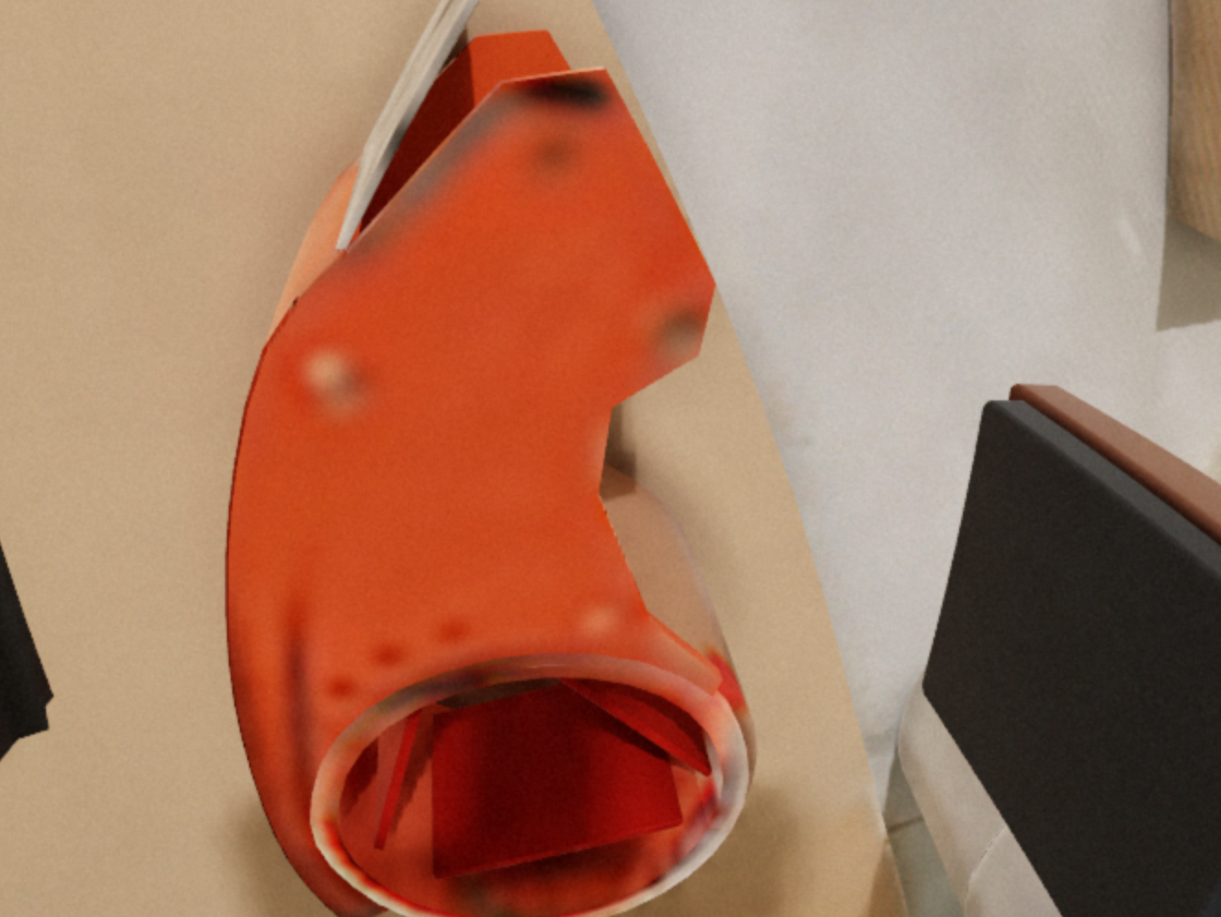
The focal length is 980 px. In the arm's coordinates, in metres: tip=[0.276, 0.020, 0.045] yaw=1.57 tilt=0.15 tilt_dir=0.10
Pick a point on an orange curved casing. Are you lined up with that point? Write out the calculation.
Orange curved casing: at (366, 537)
Where the gripper would land: (465, 298)
Offset right in the picture ≈ -0.013 m
Offset up in the picture ≈ -0.033 m
Picture right, in the arm's axes = (cos(yaw), sin(yaw)) = (cos(1.57), sin(1.57)) = (0.001, 1.000)
Picture up, in the arm's axes = (-sin(yaw), cos(yaw)) = (-1.000, 0.001)
Move = offset right · picture right + offset up · picture up = -0.013 · (0.001, 1.000) + (-0.033) · (-1.000, 0.001) = (0.033, -0.013) m
Goal = tip + move = (0.276, 0.020) + (0.033, -0.013) = (0.309, 0.007) m
Length of the move = √(0.033² + (-0.013)²) = 0.035 m
Lined up (within 0.02 m)? 0.035 ≥ 0.02, so no
